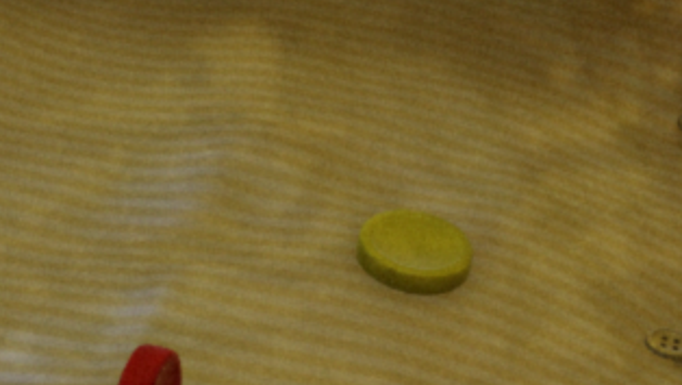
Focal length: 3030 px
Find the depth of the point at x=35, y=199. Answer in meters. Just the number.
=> 0.855
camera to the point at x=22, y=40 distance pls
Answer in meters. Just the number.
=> 0.927
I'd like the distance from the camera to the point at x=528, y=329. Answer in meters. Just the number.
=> 0.819
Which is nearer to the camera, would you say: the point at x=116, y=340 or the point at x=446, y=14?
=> point at x=116, y=340
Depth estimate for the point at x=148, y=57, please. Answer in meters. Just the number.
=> 0.928
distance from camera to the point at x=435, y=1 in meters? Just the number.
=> 0.964
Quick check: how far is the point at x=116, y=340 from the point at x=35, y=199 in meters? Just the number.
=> 0.077
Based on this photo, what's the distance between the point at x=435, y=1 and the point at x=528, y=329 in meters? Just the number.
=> 0.176
